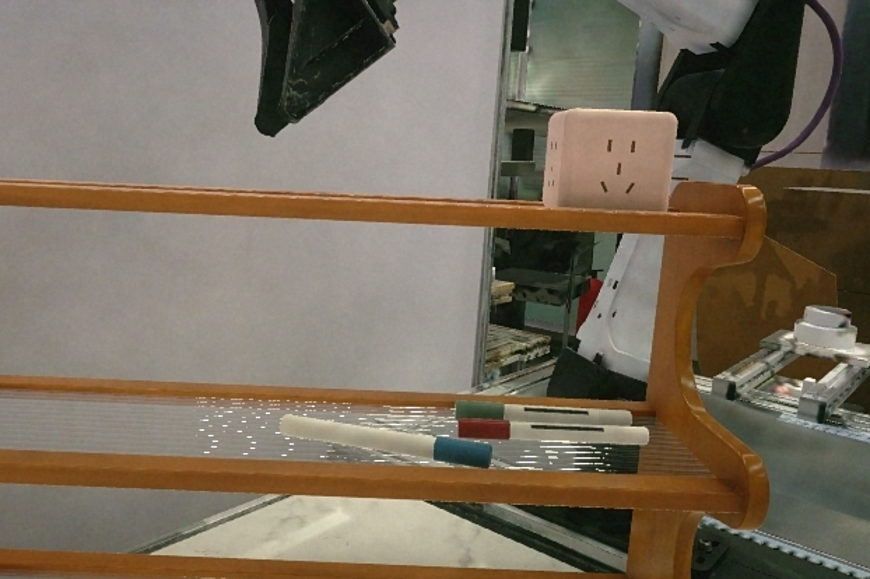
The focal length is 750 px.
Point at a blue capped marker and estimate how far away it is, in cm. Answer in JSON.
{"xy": [298, 431], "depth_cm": 42.6}
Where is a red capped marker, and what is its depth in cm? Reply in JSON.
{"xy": [533, 431], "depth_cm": 43.8}
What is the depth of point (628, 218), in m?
0.386
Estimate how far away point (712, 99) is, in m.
0.569
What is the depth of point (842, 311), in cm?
119.7
